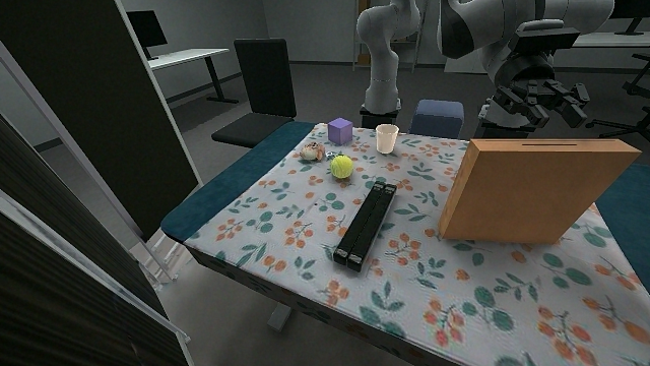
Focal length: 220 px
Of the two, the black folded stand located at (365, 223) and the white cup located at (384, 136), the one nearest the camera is the black folded stand.
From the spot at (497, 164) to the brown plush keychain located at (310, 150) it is 50.8 centimetres.
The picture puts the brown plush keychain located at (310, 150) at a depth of 74.0 centimetres.
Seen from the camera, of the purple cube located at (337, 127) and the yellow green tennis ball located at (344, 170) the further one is the purple cube.
